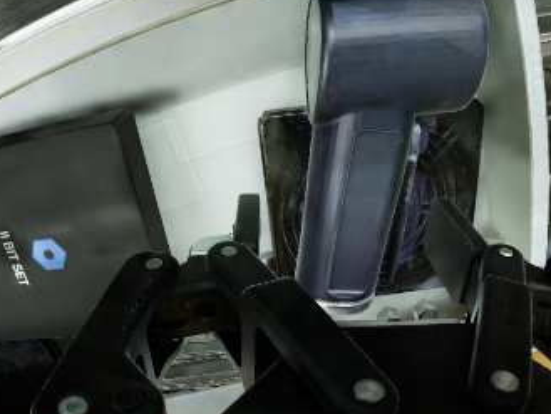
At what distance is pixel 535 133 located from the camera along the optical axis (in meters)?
0.198

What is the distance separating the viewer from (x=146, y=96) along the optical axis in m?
0.236

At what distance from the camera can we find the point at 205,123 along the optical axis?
0.806 feet

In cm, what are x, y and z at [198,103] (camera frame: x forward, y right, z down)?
(24.0, -4.0, -5.5)

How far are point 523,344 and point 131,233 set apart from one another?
18.8 centimetres

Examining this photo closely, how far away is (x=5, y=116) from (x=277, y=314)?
22.3 cm

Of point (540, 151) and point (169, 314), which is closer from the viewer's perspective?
point (169, 314)

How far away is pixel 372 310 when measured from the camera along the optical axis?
31.1cm

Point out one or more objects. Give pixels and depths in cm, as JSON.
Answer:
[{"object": "black flat case", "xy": [37, 262], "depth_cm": 23.2}]

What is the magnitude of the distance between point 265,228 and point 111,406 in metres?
0.210

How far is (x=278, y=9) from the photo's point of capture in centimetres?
22.2

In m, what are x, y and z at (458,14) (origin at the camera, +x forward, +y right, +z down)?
(0.173, 0.076, -0.081)

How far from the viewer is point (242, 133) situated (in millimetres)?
250

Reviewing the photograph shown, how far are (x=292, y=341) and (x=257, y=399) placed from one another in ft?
0.041

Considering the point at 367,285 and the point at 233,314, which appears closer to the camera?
the point at 233,314

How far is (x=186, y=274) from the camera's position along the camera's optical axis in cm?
11.6

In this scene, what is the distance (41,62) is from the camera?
154 mm
